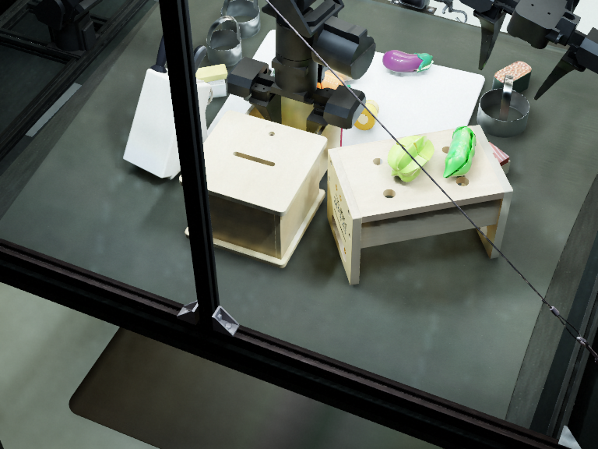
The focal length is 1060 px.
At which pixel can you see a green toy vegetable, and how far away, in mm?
(459, 135), 1347 mm

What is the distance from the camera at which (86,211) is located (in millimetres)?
1481

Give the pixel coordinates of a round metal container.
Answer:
(494, 98)

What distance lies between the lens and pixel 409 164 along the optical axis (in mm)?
1310

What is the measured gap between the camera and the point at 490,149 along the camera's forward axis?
137.2cm

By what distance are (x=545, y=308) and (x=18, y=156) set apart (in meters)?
0.785

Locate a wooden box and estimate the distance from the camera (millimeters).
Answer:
[255,195], 1345 millimeters

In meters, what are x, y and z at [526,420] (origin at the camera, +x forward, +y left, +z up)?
(1.249, -0.269, -0.231)

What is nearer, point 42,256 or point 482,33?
point 482,33

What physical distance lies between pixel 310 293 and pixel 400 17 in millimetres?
610

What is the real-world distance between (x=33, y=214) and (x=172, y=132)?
226 millimetres

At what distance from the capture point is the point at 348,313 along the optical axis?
1.357 metres

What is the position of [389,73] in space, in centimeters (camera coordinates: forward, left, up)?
(166.5, -14.3, 23.7)

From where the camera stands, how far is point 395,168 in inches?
51.79

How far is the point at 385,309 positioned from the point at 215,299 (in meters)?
0.223

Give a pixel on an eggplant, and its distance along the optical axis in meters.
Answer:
(390, 58), 1.642 meters

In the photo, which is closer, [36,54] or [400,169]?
[400,169]

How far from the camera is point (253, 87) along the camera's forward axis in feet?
4.714

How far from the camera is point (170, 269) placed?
1409 mm

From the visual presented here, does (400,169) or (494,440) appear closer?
(494,440)

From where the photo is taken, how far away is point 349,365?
128.1cm
